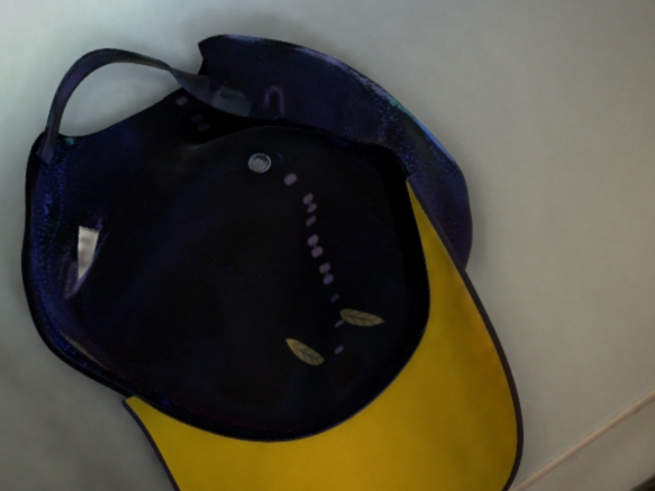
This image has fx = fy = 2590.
Prompt: Along the viewing direction, how far away is the navy cap at (338, 266)? Reply in plain English.
Response: Its depth is about 119.1 cm.

Prompt: How far is the surface at (297, 296) from me, looking through this camera? Reply in plain English.
Response: Looks like 118.3 cm.

Prompt: depth from camera for the surface at (129, 398)
Reply in plain English.
Response: 116.1 cm.

